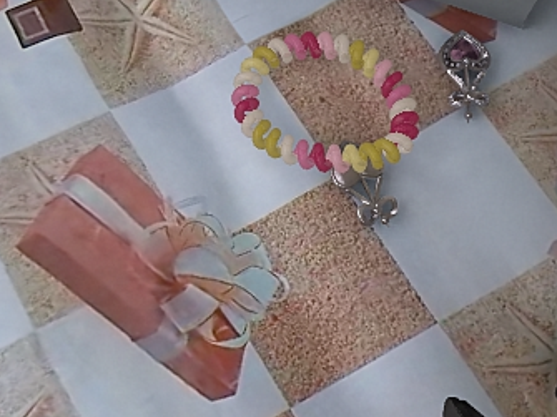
1. Is the surface at (102, 416) more distant from the camera than 10 cm?
[A] Yes
[B] No
A
2. distance from camera to the silver heart accessory seen at (481, 60)?
[A] 24 cm
[B] 80 cm
[C] 35 cm
[D] 53 cm
C
3. How far does the silver heart accessory seen at (481, 60) sit from the surface at (64, 256)?
[A] 30 cm
[B] 18 cm
B
4. Which is nearer to us in this shot, the surface at (185, 348) or the surface at (514, 63)?
[A] the surface at (514, 63)
[B] the surface at (185, 348)
B
5. Need depth of the surface at (22, 147) from the camera.
[A] 125 cm
[B] 32 cm
[C] 245 cm
[D] 64 cm
B
6. Depth estimate for the surface at (105, 279), please.
[A] 20 cm
[B] 13 cm
[C] 8 cm
[D] 31 cm
D
7. From this vantage point, how far off is the surface at (120, 401)?
[A] 44 cm
[B] 100 cm
[C] 66 cm
[D] 29 cm
D
8. Judging from the image, how far is the surface at (22, 147) from the surface at (102, 416)?
[A] 11 cm
[B] 5 cm
A
